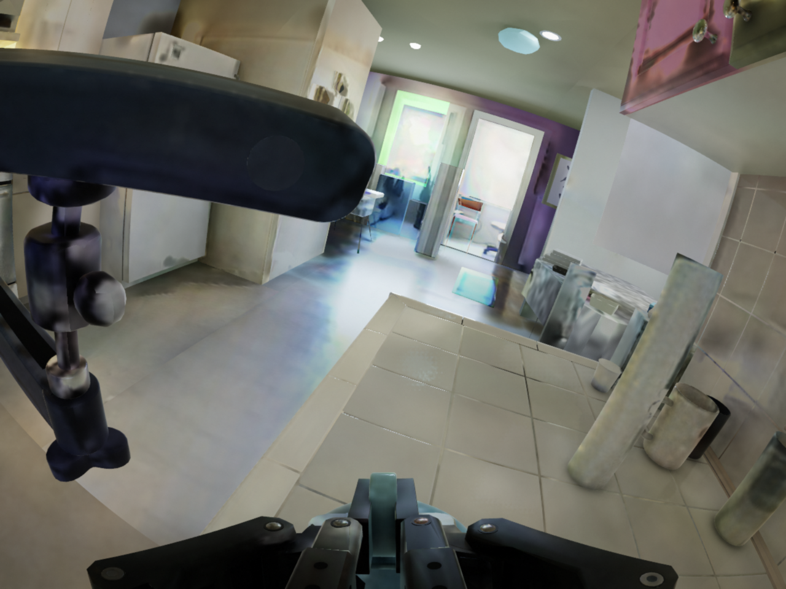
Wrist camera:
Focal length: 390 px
the tall whitish cylinder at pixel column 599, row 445 depth from viewpoint (millimetres) ... 347
side shift to align with the tall whitish cylinder (millimetres) ... 221 right
